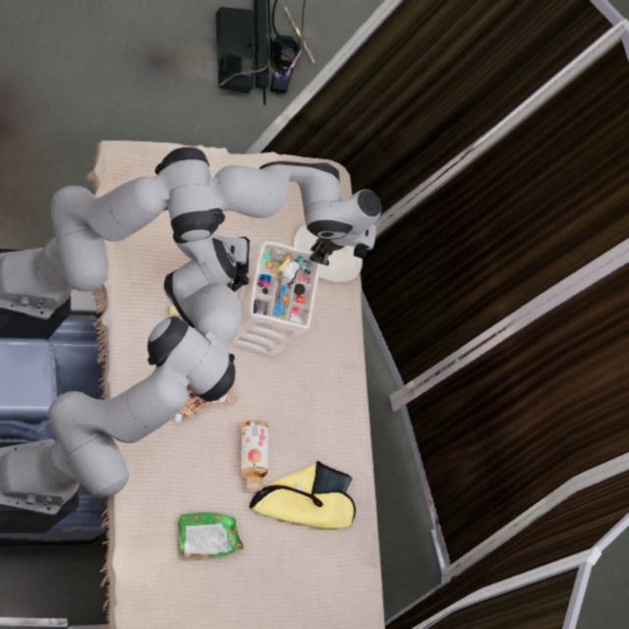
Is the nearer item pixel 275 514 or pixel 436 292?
pixel 275 514

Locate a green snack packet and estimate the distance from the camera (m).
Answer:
(199,534), 4.295 m

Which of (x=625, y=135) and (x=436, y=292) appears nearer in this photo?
(x=625, y=135)

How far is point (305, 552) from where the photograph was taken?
14.510ft

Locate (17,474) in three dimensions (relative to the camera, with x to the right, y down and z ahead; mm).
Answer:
(-707, 380, 4104)

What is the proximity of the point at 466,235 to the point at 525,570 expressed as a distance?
4.029 ft

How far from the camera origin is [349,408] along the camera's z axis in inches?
181.17

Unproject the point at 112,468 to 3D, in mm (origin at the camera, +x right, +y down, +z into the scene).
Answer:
(-453, 345, 3875)

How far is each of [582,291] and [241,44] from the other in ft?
5.90

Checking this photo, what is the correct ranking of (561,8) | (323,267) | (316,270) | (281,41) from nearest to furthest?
(561,8)
(316,270)
(323,267)
(281,41)

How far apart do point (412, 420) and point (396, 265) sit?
19.84 inches

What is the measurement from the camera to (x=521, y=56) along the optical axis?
170.83 inches

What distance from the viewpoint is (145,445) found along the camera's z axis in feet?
14.25

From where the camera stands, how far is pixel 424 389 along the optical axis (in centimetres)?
524.4

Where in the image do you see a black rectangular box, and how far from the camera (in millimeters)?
[233,53], 5619 millimeters

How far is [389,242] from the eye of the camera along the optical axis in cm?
523.4

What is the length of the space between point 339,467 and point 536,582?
91.5cm

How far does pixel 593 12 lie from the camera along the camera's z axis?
4083 millimetres

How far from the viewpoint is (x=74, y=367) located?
4715mm
